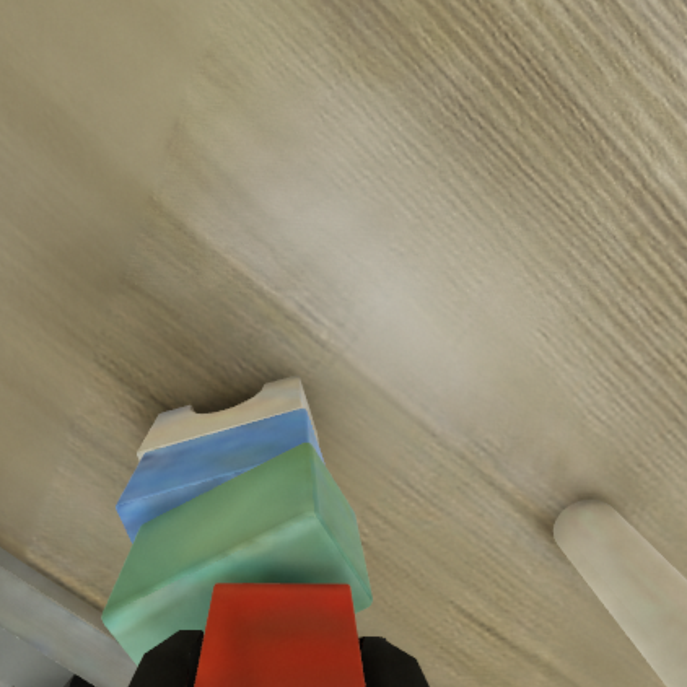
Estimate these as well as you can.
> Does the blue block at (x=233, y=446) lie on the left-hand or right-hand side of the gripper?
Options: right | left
left
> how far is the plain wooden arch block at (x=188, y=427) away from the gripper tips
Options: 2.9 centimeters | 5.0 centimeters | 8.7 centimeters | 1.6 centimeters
8.7 centimeters
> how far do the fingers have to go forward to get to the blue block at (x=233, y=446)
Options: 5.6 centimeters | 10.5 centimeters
5.6 centimeters
